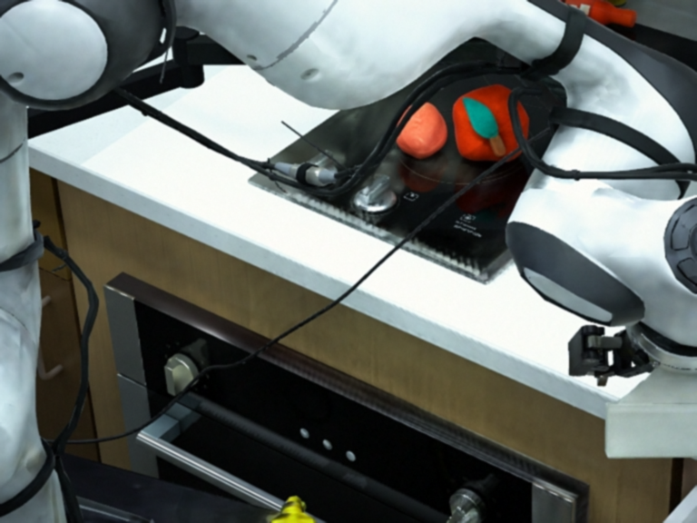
how far is it point (572, 388) to the oven knob at pixel (464, 500)
Give it in feet.

0.7 ft

need distance point (428, 27) to the hob knob at pixel (378, 198)
Give it in feet.

2.4 ft

Which is further into the scene, point (471, 83) or point (572, 388)?

point (471, 83)

What's the 3D distance point (564, 473) to point (398, 177)? Give it in feet.

1.2 ft

Estimate how far from the lens the oven knob at pixel (464, 500) is. Give it in feet.

6.3 ft

